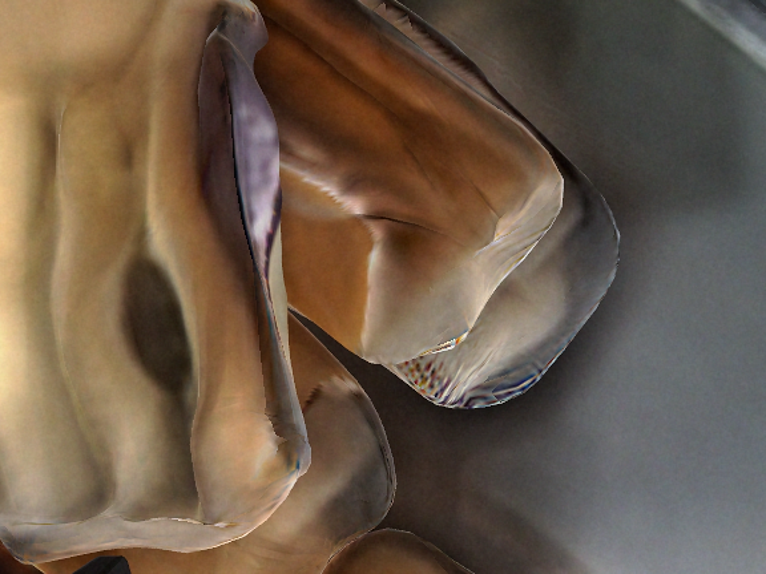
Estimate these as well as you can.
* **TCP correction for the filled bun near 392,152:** left by 27 millimeters, up by 7 millimeters
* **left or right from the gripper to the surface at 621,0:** right
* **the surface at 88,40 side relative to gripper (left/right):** left
